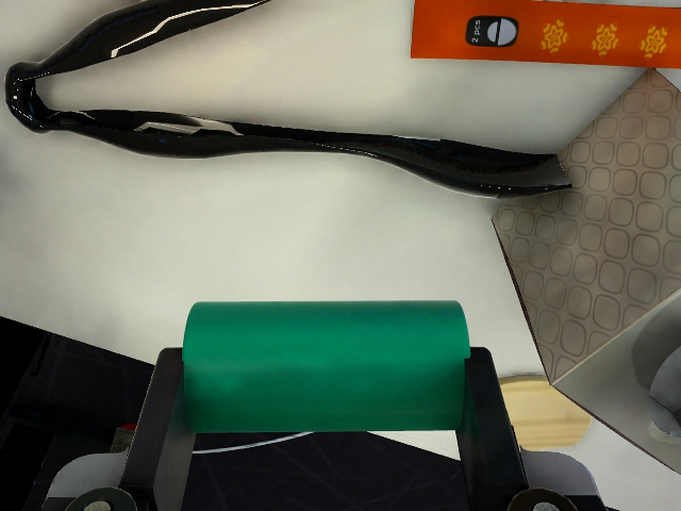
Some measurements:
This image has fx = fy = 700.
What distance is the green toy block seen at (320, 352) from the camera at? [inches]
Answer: Around 5.7 inches.
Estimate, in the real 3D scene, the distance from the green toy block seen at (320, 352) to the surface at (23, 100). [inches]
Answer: Around 10.2 inches.
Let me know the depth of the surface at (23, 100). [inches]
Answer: Around 13.2 inches.
